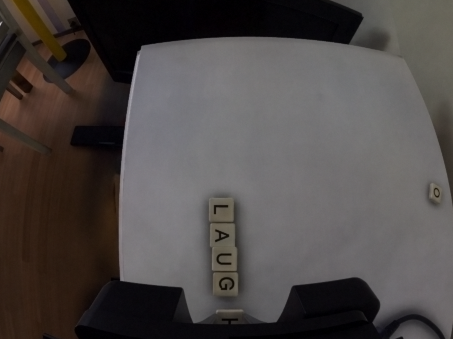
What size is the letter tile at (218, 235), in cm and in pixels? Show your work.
Actual size ~ 1.9 cm
Edges: (209, 235), (234, 235)
Size in pixels = 234 - 209 = 25 px
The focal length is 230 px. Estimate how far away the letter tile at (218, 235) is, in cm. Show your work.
Depth = focal length * actual size / size in pixels = 230 * 1.9 / 25 = 17.5 cm
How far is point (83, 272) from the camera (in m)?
0.73
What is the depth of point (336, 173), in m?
0.19
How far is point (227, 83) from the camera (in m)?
0.21
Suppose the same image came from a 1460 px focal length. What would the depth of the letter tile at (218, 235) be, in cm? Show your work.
Depth = focal length * actual size / size in pixels = 1460 * 1.9 / 25 = 111.0 cm
